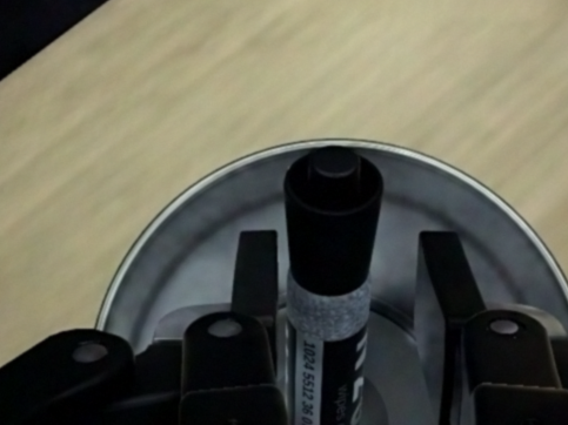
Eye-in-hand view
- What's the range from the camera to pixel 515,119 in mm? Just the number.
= 294
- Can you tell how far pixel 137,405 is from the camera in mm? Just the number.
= 120
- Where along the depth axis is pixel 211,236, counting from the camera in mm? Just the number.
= 188
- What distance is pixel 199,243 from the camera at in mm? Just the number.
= 186
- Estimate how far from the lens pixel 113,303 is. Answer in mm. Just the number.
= 160
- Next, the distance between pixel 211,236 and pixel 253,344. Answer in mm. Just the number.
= 68
